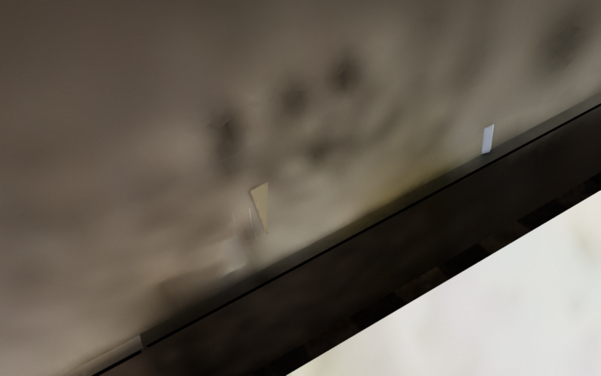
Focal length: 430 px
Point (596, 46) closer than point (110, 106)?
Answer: nope
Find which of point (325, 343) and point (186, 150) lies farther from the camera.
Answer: point (325, 343)
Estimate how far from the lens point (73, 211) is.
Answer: 1.30 m
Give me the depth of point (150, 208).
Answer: 1.42 m
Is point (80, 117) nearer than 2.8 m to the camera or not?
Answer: yep
